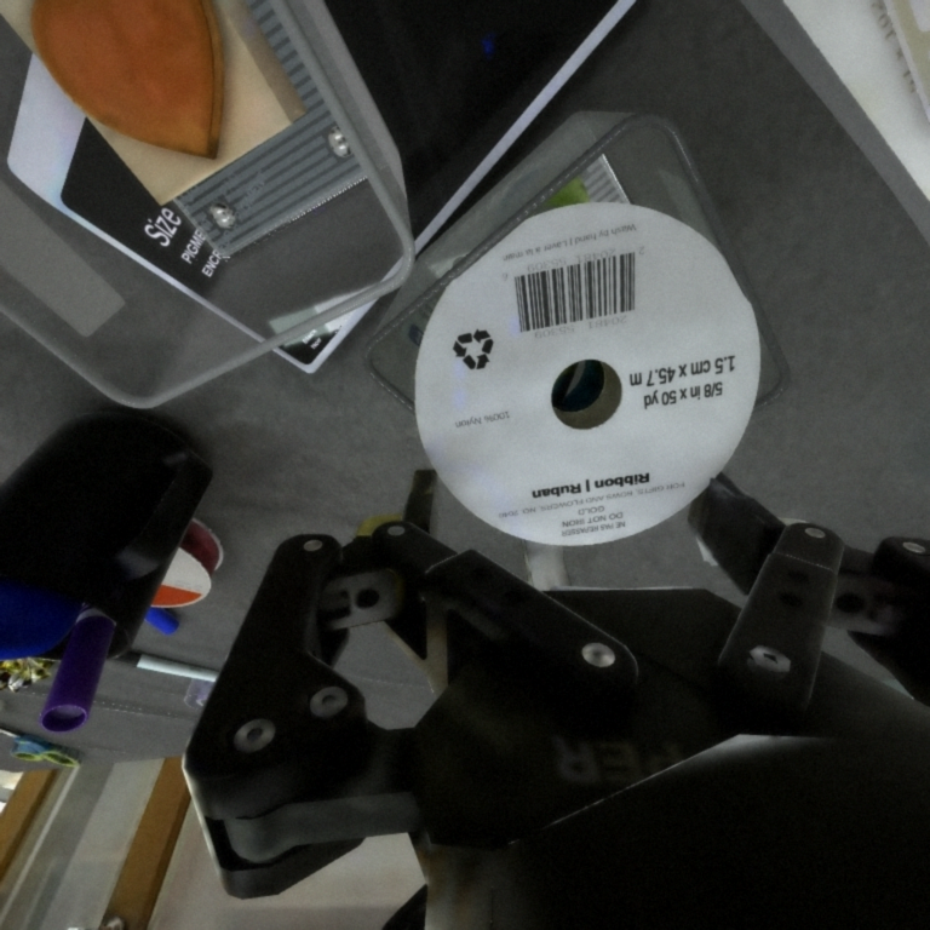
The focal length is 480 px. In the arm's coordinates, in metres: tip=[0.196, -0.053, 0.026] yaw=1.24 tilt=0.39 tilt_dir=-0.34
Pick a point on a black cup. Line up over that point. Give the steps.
Black cup: pixel (121, 540)
Where the gripper would land: (556, 469)
Offset right in the picture ≈ -0.186 m
Offset up in the picture ≈ -0.051 m
Picture right, in the arm's axes = (cos(yaw), sin(yaw)) = (cos(1.24), sin(1.24)) = (0.325, 0.946)
Picture up, in the arm's axes = (-sin(yaw), cos(yaw)) = (-0.946, 0.325)
Move = offset right * picture right + offset up * picture up = -0.186 * (0.325, 0.946) + (-0.051) * (-0.946, 0.325) = (-0.012, -0.193) m
Goal = tip + move = (0.196, -0.053) + (-0.012, -0.193) = (0.184, -0.246) m
Length of the move = sqrt((-0.012)^2 + (-0.193)^2) = 0.193 m
Lined up to begin with (within 0.02 m)? 0.193 >= 0.02, so no
